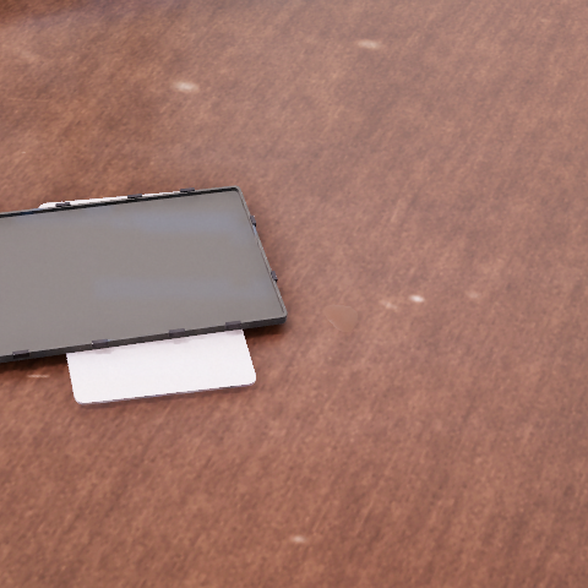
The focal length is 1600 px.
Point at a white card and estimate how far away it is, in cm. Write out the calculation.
Location: (183, 368)
Edge pixels: (71, 381), (249, 356)
Size in pixels = √((249 - 71)² + (381 - 356)²) = 180 px
True size ≈ 5.5 cm
Distance from the camera = focal length · true size / size in pixels = 1600 · 5.5 / 180 = 48.9 cm
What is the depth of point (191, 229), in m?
0.53
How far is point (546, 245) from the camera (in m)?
0.54
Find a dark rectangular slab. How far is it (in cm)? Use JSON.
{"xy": [103, 279], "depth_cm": 50.6}
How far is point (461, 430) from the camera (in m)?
0.48
